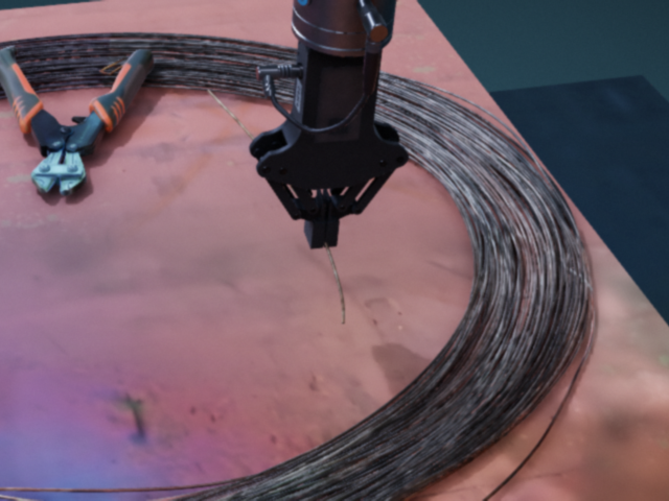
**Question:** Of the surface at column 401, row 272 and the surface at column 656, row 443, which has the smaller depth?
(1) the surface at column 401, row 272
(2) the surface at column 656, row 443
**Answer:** 2

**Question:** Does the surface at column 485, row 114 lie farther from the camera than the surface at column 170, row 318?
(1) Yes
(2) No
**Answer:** 1

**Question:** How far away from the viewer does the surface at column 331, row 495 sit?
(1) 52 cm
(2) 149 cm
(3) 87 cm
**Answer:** 3

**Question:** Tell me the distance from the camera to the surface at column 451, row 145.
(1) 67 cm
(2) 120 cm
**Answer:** 2

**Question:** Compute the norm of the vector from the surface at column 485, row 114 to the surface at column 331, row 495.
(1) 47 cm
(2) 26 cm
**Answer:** 1

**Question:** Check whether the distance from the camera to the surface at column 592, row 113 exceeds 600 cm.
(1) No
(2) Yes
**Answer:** 1

